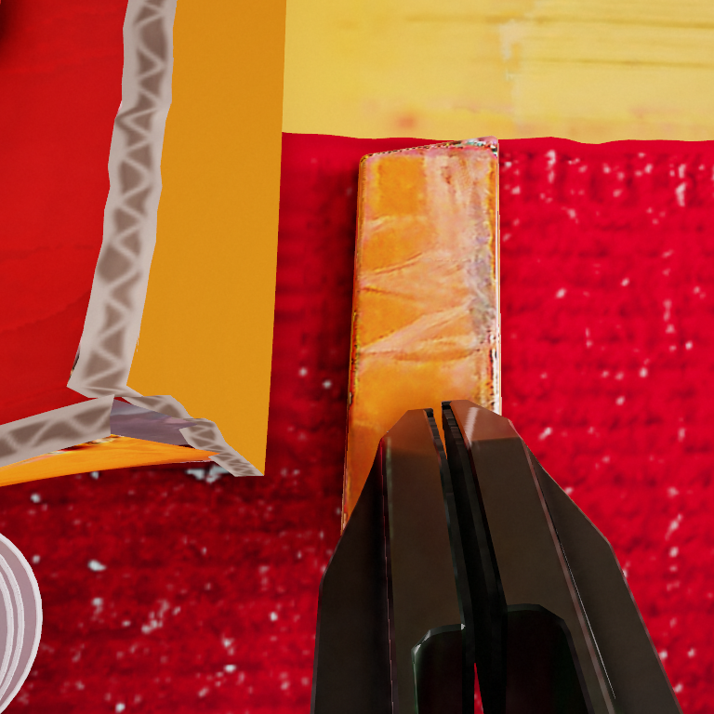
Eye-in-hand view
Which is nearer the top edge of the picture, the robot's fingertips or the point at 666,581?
The robot's fingertips are closer to the top edge than the point at 666,581.
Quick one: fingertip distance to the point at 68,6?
Around 11.2 cm, I'd say.
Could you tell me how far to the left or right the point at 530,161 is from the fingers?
My estimate is 2.2 cm to the right.
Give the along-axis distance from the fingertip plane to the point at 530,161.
Estimated 4.1 cm.
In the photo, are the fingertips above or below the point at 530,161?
In the photo, the fingertips are below the point at 530,161.
